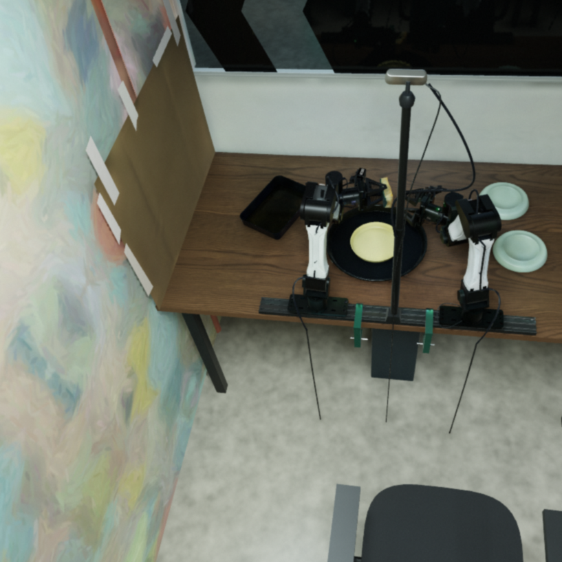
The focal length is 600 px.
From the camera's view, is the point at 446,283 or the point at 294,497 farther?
the point at 294,497

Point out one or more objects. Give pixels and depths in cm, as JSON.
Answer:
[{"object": "yellow plate", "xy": [366, 236], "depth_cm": 221.3}, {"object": "rectangular black tray", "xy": [272, 204], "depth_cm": 236.8}]

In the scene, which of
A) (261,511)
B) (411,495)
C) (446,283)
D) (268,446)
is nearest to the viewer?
(411,495)

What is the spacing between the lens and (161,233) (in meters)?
2.12

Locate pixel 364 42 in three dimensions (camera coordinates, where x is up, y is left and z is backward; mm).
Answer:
(825, -290, -2115)

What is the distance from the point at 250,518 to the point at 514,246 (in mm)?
1454

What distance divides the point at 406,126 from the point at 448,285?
0.82m

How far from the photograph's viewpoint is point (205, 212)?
238.9 cm

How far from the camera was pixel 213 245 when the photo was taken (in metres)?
2.28

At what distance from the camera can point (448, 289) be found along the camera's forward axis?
2041 mm

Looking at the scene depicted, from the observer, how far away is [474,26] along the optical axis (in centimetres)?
199.6

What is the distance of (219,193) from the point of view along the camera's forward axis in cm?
244.5

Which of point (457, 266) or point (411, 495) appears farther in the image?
point (457, 266)

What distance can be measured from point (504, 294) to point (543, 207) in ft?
1.44

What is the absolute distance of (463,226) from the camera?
5.544 feet

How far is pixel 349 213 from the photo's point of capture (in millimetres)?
2277

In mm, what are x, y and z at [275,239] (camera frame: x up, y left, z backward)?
(156, 20, -2256)

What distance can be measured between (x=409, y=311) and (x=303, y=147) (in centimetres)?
89.0
